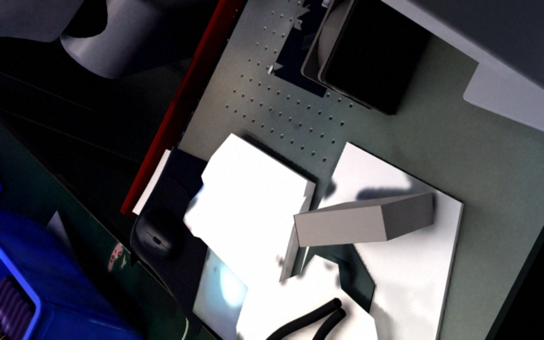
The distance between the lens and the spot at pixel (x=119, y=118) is 3.25 meters.
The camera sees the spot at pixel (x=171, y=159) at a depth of 1.43 meters.
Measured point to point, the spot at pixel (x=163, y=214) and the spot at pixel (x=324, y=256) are 0.35 meters apart.
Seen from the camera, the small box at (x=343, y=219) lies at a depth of 0.98 meters.
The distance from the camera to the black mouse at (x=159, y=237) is 1.33 meters.
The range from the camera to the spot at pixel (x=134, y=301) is 1.46 meters.
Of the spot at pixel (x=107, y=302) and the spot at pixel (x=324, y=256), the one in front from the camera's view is the spot at pixel (x=324, y=256).
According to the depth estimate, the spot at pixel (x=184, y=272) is 1.31 meters from the camera.
